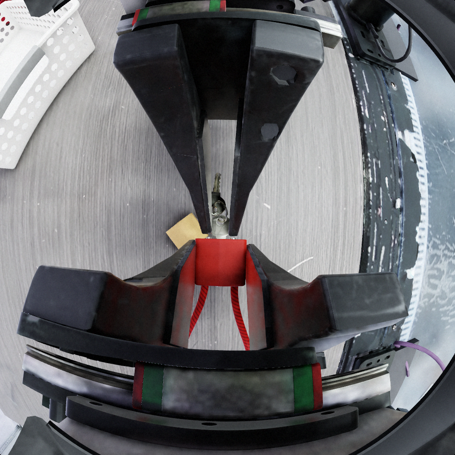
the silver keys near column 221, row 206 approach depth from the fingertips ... 2cm
